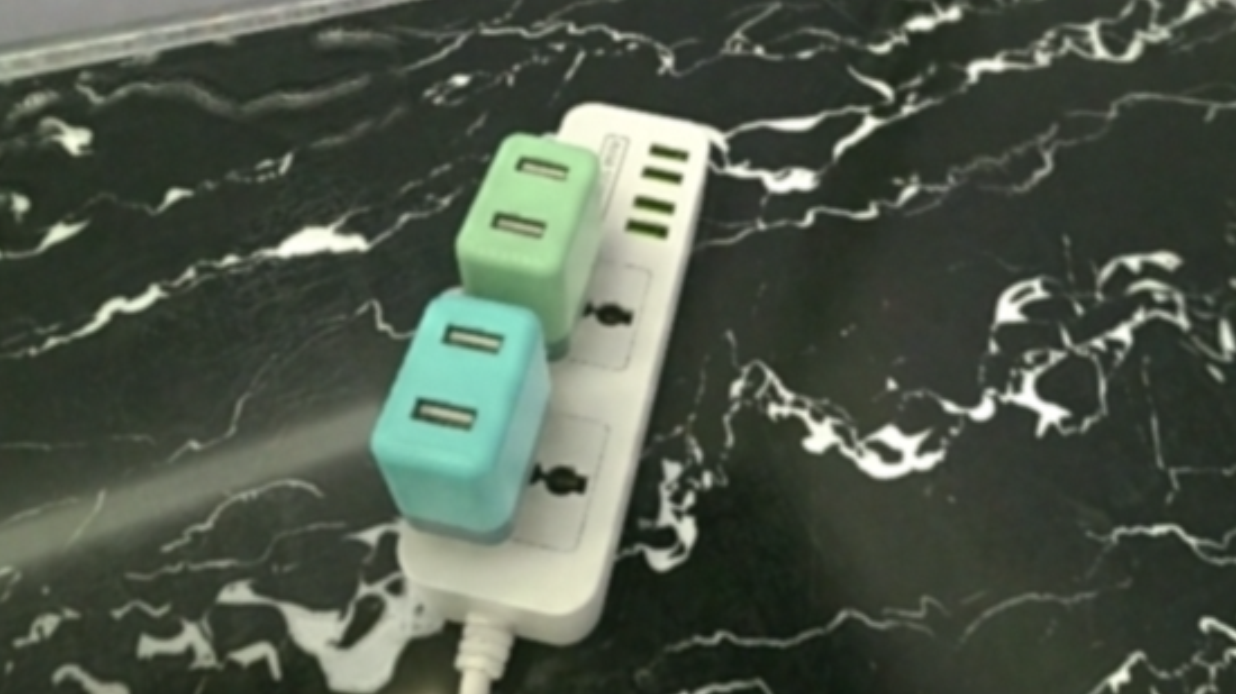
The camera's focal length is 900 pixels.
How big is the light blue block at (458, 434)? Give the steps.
True span ≈ 5.6 cm
Endpoints: (428, 534), (499, 303)
Apparent span = sqrt((499 - 428)^2 + (534 - 303)^2) = 242 px
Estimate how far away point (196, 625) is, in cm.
22.4
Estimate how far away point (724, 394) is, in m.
0.273
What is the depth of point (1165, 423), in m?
0.280
